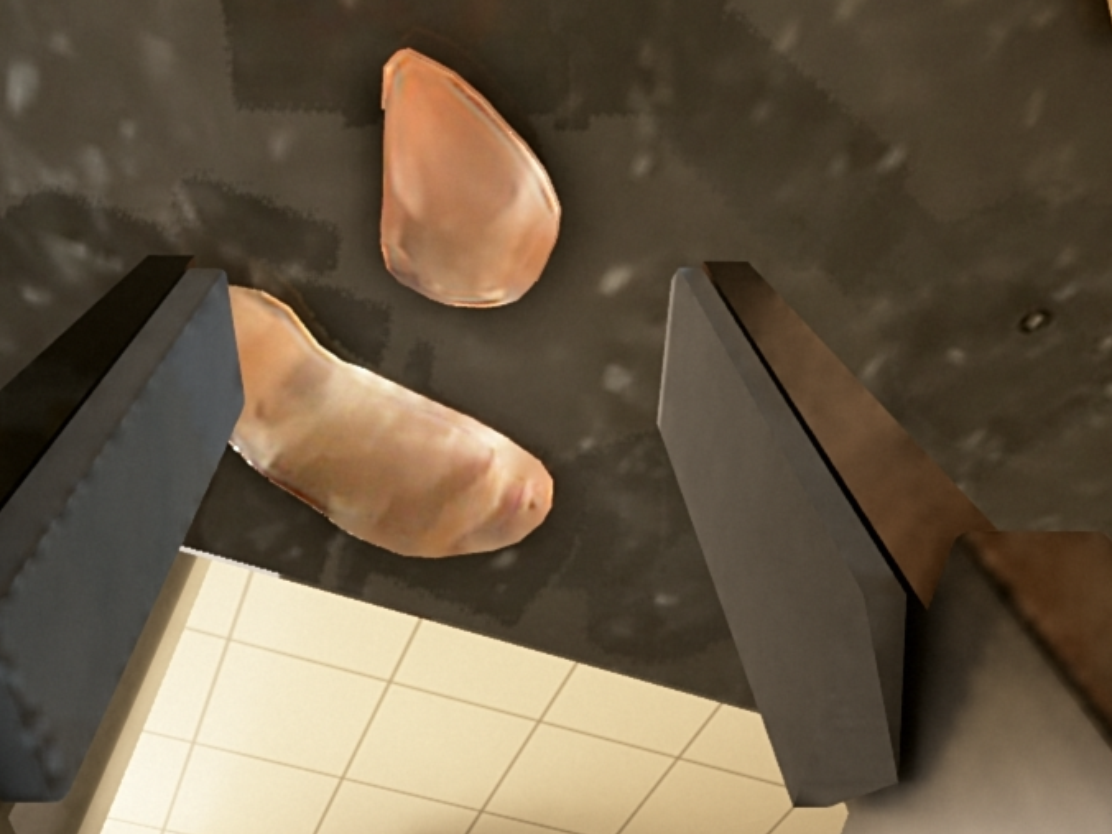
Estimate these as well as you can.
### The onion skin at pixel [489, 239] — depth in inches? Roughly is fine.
5

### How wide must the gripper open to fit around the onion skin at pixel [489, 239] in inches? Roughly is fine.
1

